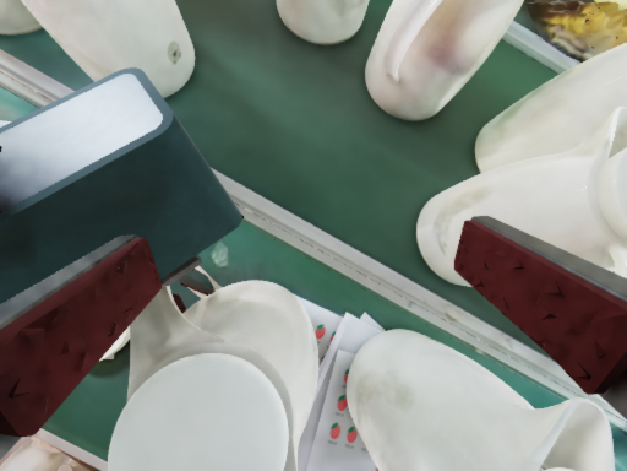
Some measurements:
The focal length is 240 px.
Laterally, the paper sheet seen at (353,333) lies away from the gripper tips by six centimetres to the right.
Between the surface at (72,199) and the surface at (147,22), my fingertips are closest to the surface at (72,199).
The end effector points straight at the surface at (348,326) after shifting six centimetres to the right and twenty-one centimetres down.
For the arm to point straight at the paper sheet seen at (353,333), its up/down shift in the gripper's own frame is twenty-two centimetres down.
